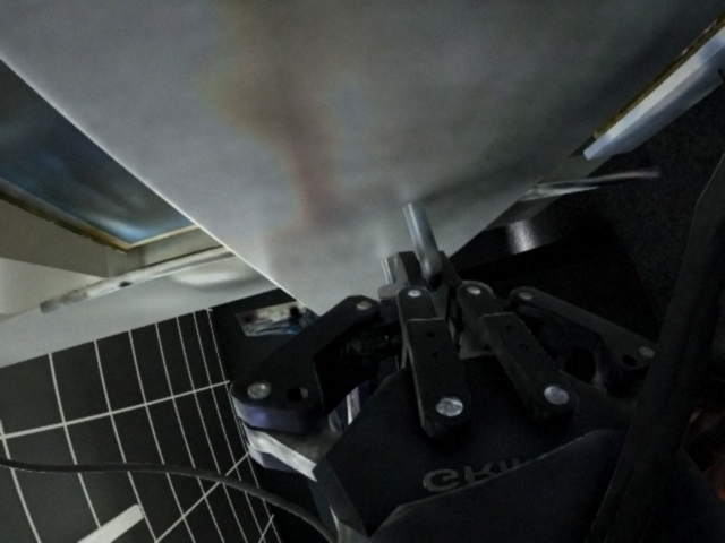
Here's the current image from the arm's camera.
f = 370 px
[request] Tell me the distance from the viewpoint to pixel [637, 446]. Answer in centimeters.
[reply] 2.9 cm
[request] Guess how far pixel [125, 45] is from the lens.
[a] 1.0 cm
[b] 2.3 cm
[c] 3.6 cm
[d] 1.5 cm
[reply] c
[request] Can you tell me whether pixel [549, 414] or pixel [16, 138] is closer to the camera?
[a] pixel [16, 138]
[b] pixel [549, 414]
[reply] b
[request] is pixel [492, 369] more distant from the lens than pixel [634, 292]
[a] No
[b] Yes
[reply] a
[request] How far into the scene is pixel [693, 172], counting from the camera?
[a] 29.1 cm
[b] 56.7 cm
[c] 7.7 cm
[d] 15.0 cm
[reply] b
